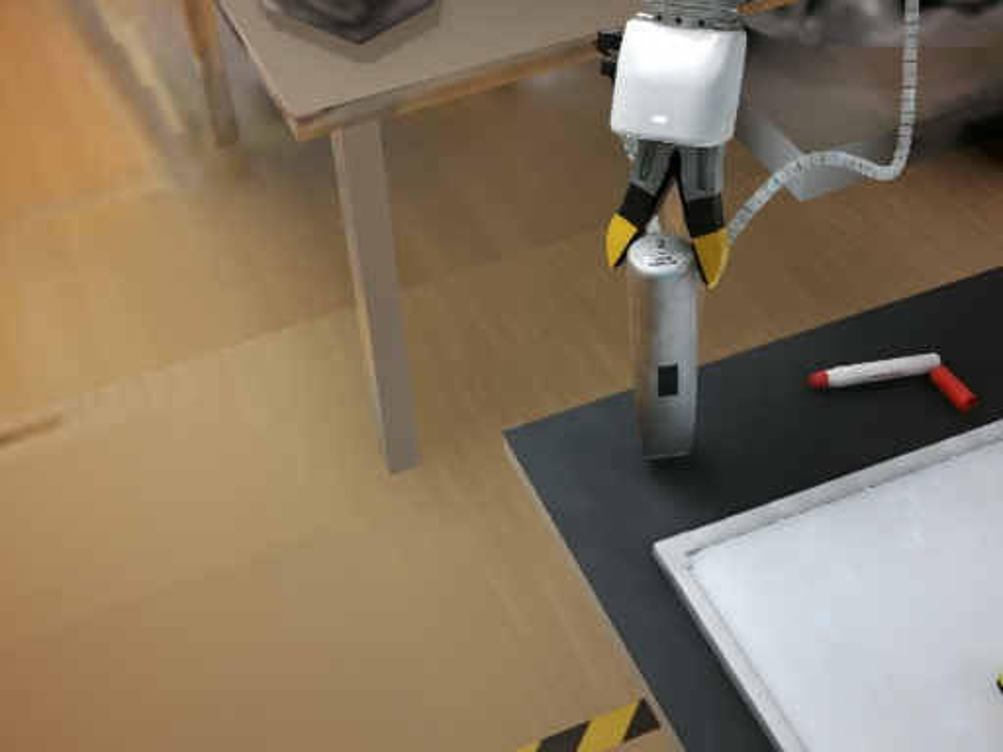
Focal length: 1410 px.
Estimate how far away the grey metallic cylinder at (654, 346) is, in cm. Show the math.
Physical size ≈ 5.0 cm
Edges: (630, 346), (696, 346)
Apparent size = 696 - 630 = 66 px
Depth = focal length * physical size / apparent size = 1410 * 5.0 / 66 = 106.8 cm
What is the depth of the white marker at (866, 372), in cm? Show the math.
Physical size ≈ 12.0 cm
Edges: (805, 382), (940, 361)
Apparent size = sqrt((940 - 805)^2 + (382 - 361)^2) = 137 px
Depth = focal length * physical size / apparent size = 1410 * 12.0 / 137 = 123.5 cm
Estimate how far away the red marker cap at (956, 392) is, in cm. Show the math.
Physical size ≈ 4.4 cm
Edges: (934, 370), (971, 407)
Apparent size = sqrt((971 - 934)^2 + (407 - 370)^2) = 52 px
Depth = focal length * physical size / apparent size = 1410 * 4.4 / 52 = 119.3 cm
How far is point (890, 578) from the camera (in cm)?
107.0
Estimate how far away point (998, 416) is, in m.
1.197
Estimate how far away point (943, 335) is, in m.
1.270
